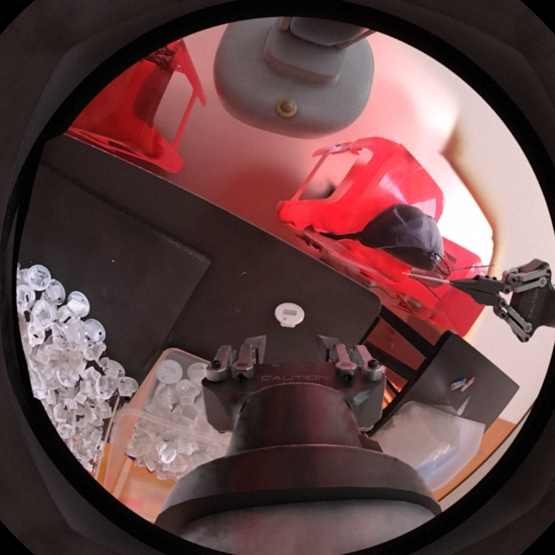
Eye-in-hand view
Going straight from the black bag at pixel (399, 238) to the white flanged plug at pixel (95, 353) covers 62 centimeters.
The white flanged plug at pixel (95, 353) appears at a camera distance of 24 centimeters.
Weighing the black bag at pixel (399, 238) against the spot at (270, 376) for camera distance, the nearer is the spot at (270, 376).
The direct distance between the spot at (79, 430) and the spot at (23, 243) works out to 28 centimeters.
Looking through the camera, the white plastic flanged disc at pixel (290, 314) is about 30 centimeters away.
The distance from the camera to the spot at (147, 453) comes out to 25 centimeters.
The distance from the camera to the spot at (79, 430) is 25 centimeters.
